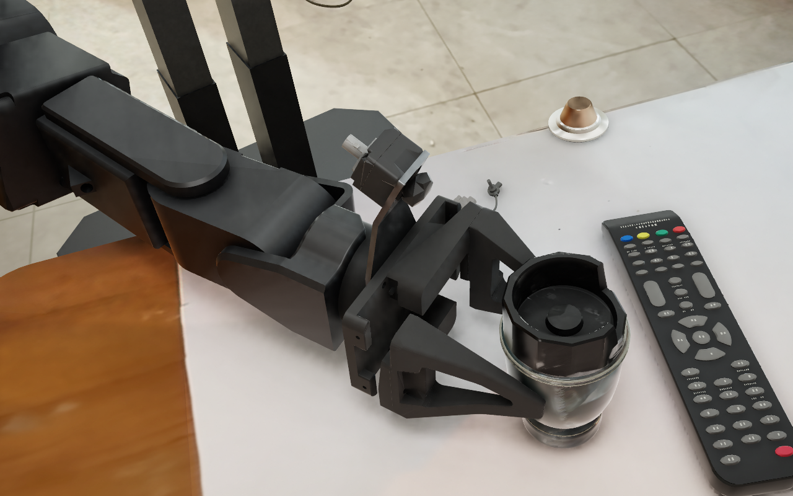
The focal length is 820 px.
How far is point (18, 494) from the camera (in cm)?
46.0
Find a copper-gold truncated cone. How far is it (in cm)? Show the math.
Location: (580, 129)
Edges: (561, 140), (594, 107)
Span in the image = √((594 − 561)² + (140 − 107)²) = 47 px
Real span ≈ 3.5 cm
Distance = focal length × real span / span in the image = 820 × 3.5 / 47 = 61.1 cm
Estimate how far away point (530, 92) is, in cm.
190.7
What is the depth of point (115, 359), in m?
0.521
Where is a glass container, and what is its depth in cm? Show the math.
Location: (587, 348)
Edges: (506, 364), (630, 333)
Span in the image = √((630 − 506)² + (364 − 333)²) = 128 px
Real span ≈ 6.1 cm
Distance = focal length × real span / span in the image = 820 × 6.1 / 128 = 39.1 cm
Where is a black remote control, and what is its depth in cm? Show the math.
Location: (719, 414)
Edges: (661, 370), (743, 334)
Span in the image = √((743 − 661)² + (370 − 334)²) = 90 px
Real span ≈ 5.0 cm
Distance = focal length × real span / span in the image = 820 × 5.0 / 90 = 45.6 cm
